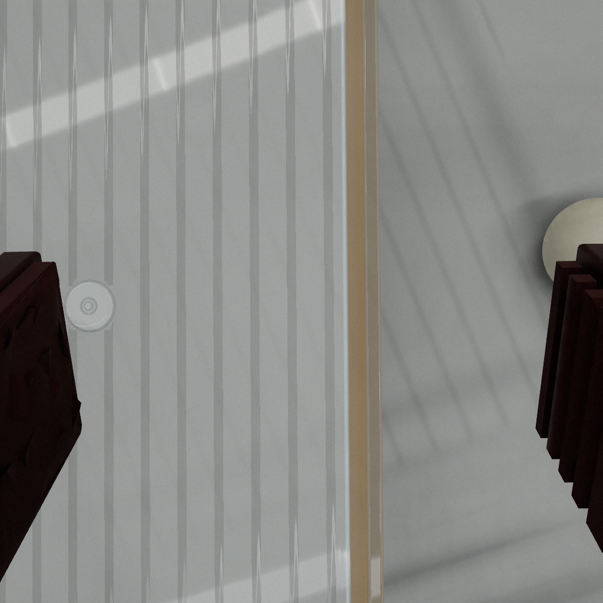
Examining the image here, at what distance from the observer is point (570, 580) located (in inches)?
7.49

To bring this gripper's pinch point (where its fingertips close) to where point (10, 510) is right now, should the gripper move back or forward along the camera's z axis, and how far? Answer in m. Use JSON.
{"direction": "back", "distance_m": 0.016}

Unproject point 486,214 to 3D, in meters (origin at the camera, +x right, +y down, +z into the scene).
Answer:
(0.050, -0.024, 0.194)

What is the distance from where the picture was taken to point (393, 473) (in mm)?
194

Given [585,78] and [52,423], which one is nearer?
[52,423]

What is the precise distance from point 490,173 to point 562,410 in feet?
0.435

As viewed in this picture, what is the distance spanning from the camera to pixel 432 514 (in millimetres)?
193

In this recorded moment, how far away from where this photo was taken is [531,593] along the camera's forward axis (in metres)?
0.191

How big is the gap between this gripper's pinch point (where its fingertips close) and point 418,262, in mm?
121

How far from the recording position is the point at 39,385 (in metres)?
0.069

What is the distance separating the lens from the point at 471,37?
0.641 feet

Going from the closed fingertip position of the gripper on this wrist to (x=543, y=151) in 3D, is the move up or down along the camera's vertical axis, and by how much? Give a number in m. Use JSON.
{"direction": "up", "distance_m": 0.046}

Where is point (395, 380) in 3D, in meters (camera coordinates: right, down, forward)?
(0.026, 0.021, 0.195)

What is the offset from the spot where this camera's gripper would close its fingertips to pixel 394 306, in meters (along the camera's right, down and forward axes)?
(0.025, -0.003, 0.116)

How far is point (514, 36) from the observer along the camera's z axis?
19.5 cm

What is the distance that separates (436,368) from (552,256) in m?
0.043

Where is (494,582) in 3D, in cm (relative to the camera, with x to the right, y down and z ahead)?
(5.2, 7.6, 19.1)

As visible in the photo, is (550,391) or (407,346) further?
(407,346)

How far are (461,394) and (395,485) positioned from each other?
0.031 m

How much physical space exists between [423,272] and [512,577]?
0.281ft

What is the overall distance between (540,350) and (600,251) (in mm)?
126

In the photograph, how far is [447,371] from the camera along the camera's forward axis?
0.635 feet

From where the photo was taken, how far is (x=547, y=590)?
0.191 meters

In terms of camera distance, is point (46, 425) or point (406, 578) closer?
point (46, 425)

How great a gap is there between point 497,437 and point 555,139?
0.082 meters
